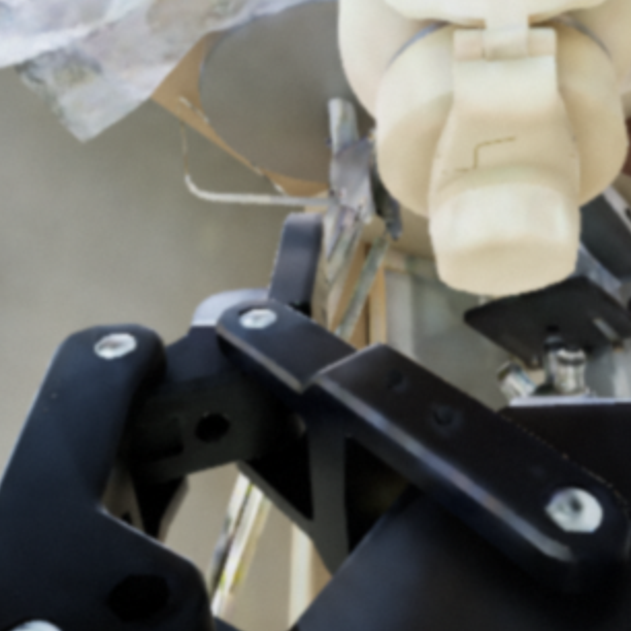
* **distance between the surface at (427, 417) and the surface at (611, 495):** 2.1 cm
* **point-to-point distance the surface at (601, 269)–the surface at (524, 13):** 46.3 cm
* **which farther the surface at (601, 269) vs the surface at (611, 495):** The surface at (601, 269)
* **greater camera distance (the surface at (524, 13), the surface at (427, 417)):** The surface at (524, 13)
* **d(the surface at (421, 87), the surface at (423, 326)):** 49.3 cm
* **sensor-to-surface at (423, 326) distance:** 67.7 cm
